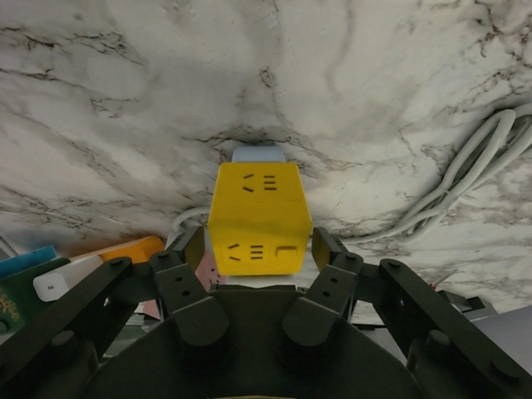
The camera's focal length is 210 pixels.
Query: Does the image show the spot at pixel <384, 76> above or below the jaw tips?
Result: above
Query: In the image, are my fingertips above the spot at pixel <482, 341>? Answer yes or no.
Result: yes
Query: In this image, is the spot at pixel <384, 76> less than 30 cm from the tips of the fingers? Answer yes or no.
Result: yes
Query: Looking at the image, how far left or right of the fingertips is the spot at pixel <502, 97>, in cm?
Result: 18.2 cm right
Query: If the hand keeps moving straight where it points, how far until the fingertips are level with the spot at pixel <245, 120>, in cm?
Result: about 3.5 cm
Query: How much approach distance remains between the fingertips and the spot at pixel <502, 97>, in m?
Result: about 0.030 m
